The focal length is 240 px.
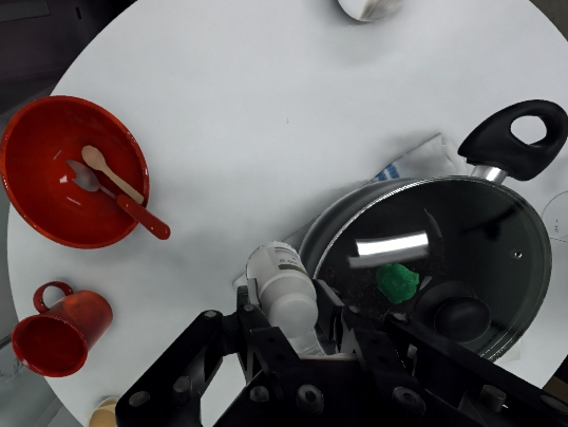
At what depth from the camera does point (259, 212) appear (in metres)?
0.335

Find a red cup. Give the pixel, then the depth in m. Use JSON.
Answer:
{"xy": [65, 351], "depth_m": 0.254}

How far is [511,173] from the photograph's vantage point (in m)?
0.284

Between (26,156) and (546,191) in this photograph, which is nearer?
(26,156)

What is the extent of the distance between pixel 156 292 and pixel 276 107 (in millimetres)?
302

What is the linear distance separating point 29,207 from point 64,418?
0.686 meters

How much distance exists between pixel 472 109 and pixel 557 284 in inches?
12.23

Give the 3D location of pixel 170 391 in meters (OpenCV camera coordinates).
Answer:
(-0.035, 0.055, 0.060)

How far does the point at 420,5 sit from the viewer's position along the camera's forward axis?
1.142 ft

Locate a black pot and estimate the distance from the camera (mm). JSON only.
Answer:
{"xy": [509, 153], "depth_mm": 269}

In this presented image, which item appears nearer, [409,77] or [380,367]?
[380,367]

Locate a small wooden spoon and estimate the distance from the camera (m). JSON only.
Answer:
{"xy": [91, 159], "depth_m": 0.264}

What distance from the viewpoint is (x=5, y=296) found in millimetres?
540

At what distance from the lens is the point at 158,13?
0.280m

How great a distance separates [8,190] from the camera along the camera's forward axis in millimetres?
211

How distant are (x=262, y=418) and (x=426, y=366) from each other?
0.075m

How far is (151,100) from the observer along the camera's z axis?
0.941 ft

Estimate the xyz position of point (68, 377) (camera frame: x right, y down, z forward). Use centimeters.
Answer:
(-36.1, 27.3, 29.6)

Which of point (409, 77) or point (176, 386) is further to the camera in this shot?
point (409, 77)

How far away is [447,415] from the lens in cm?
7.2
